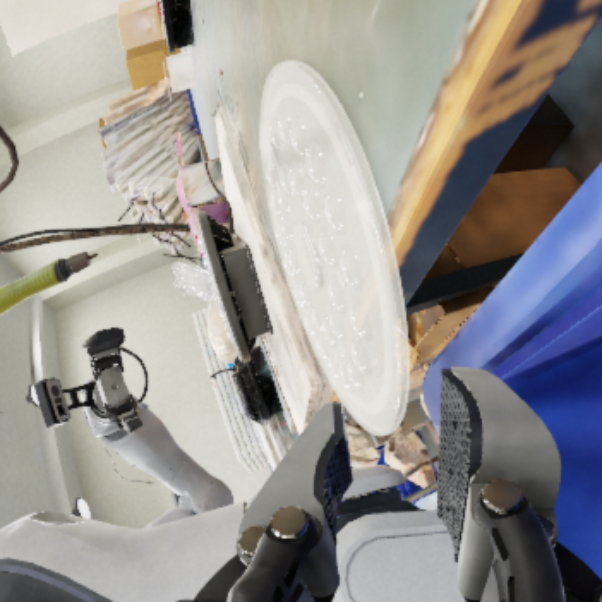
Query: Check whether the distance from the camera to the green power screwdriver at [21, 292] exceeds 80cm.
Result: no
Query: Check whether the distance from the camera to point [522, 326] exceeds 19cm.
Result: no
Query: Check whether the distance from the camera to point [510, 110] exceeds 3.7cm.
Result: yes
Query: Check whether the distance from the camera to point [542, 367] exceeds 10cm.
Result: yes
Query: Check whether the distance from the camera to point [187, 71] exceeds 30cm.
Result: yes
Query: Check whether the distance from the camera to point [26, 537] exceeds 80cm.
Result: no
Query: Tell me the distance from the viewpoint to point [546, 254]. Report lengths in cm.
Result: 9cm
